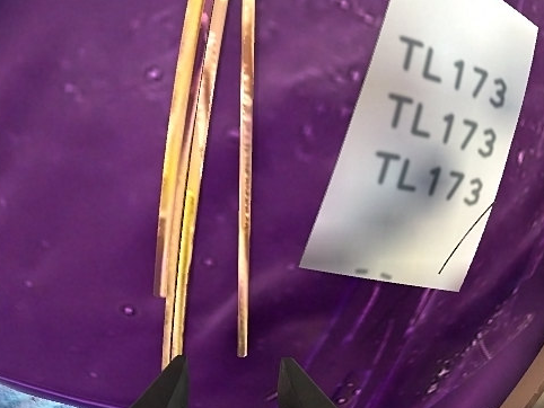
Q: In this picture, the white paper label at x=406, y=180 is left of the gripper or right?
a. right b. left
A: a
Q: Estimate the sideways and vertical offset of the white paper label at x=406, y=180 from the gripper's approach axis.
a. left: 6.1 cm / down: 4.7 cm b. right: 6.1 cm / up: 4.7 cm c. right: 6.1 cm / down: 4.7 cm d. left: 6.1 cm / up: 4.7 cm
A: b
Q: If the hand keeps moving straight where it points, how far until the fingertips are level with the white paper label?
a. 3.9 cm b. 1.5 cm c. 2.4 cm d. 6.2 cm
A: a
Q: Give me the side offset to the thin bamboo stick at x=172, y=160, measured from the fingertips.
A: Left: 1.9 cm
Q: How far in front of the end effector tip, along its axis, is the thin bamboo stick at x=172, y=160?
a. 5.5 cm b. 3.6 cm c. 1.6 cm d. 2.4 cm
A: b
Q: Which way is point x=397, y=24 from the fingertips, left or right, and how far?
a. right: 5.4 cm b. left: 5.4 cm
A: a
